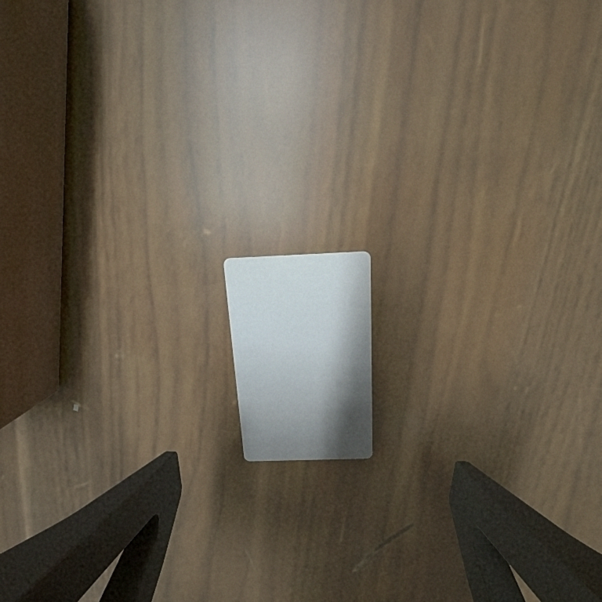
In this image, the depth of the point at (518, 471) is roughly 162 mm.
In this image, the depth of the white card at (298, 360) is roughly 150 mm.
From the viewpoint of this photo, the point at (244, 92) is 129 mm away.
